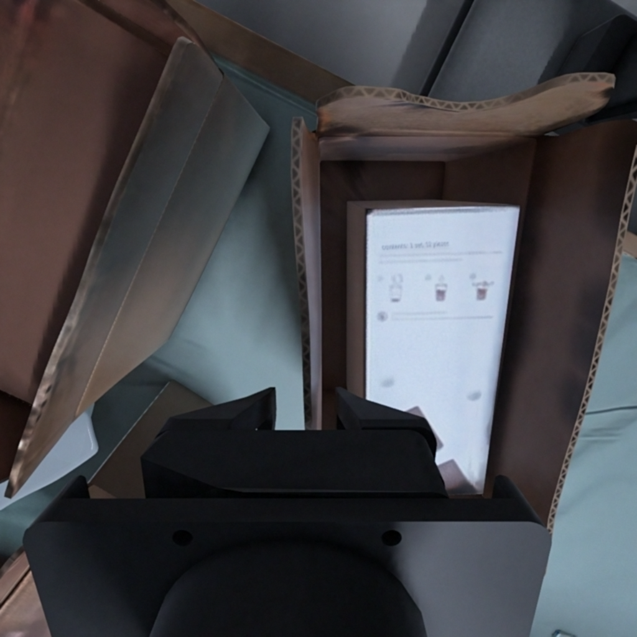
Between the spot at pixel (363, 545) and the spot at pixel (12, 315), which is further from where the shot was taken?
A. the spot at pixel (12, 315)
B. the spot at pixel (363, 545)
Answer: A. the spot at pixel (12, 315)
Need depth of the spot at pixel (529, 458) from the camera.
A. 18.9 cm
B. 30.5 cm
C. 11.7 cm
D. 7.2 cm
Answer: A. 18.9 cm
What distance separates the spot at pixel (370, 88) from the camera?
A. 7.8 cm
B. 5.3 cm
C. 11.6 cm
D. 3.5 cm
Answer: C. 11.6 cm
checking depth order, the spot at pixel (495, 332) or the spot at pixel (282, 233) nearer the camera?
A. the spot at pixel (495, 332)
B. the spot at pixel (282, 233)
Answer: A. the spot at pixel (495, 332)
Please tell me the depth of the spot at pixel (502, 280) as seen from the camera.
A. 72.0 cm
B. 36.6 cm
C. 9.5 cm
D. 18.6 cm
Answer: D. 18.6 cm
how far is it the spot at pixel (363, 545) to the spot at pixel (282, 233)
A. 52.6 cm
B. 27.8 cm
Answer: B. 27.8 cm
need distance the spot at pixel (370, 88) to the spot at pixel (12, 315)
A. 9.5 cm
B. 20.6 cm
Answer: B. 20.6 cm
